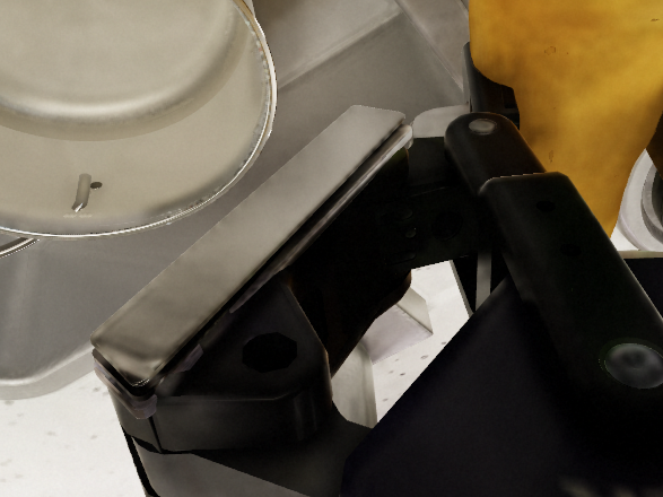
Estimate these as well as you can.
measured depth of the silver pot located at 90,15 (m): 0.28
measured depth of the point at 184,121 (m): 0.30
measured depth of the point at 6,216 (m): 0.27
measured depth of the point at 361,237 (m): 0.12
measured depth of the point at 98,423 (m): 0.38
measured depth of the point at 568,202 (m): 0.09
the point at 27,389 z-depth (m): 0.34
